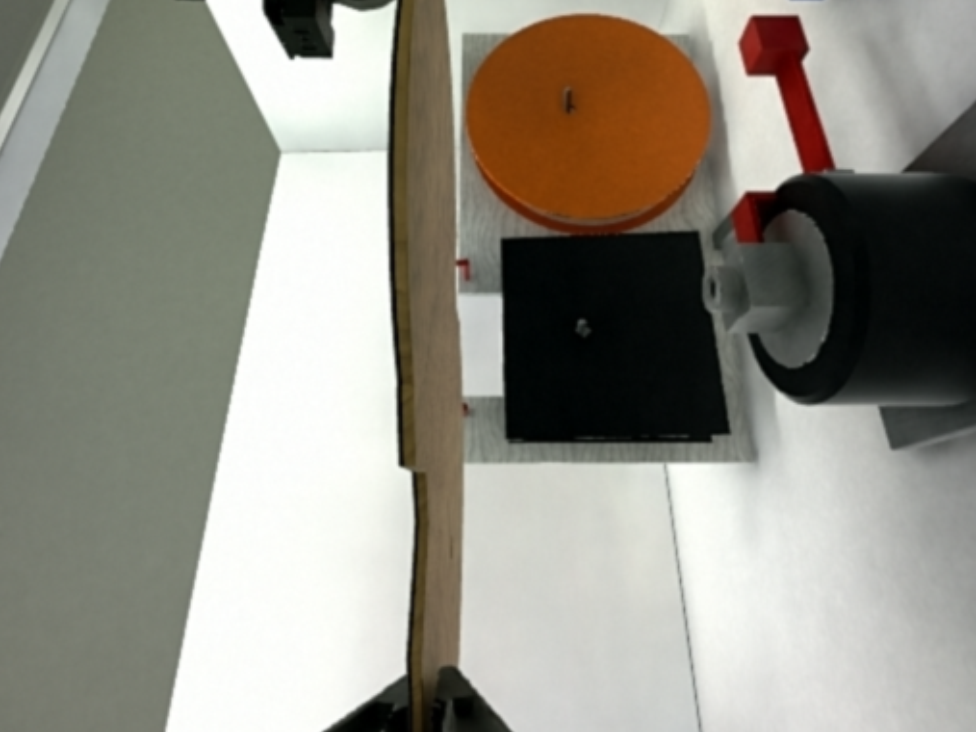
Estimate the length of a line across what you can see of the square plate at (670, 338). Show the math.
True size: about 14.1 cm
Edges: (502, 340), (716, 332)
Apparent size = sqrt((716 - 502)^2 + (340 - 332)^2) = 214 px
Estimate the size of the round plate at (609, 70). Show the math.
True size: about 18.7 cm
Edges: (466, 116), (709, 116)
Apparent size = 709 - 466 = 243 px
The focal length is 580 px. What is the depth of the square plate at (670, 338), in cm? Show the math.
Depth = focal length * true size / apparent size = 580 * 14.1 / 214 = 38.2 cm
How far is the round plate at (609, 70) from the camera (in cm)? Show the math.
Depth = focal length * true size / apparent size = 580 * 18.7 / 243 = 44.6 cm
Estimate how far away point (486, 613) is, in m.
0.539
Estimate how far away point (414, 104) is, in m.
0.099
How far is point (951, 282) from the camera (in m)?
0.181
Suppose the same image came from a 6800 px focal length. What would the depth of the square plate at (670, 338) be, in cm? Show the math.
Depth = focal length * true size / apparent size = 6800 * 14.1 / 214 = 448.0 cm
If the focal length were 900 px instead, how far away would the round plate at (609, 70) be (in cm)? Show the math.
Depth = focal length * true size / apparent size = 900 * 18.7 / 243 = 69.3 cm
